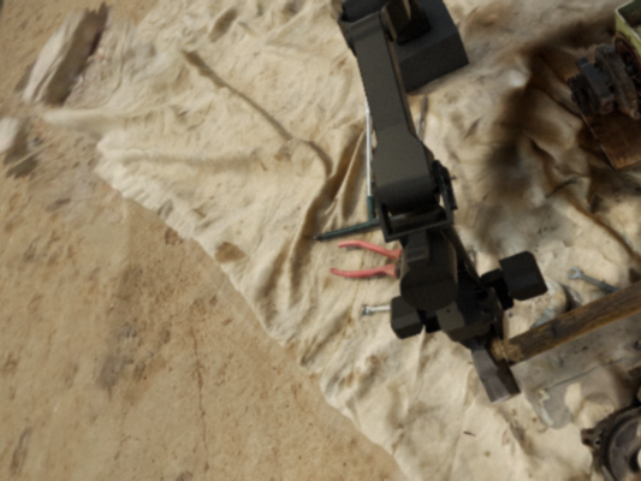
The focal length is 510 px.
> How far does the camera sit from the spot at (205, 33)?
Maybe 61.4 inches.
> How far away from the viewer does the spot at (224, 23) sit?
Somewhere near 60.8 inches.
> Please report the distance between the lens and the dark rotor seen at (589, 89).
I'd estimate 29.1 inches.
> Range to the spot at (562, 385)?
Maybe 26.5 inches.
> Okay, the spot at (168, 431) versus the spot at (512, 413): which one's closer to the camera?
The spot at (512, 413) sits closer.
> From the dark rotor seen at (589, 89), how far is the spot at (512, 413)?
Approximately 18.1 inches.
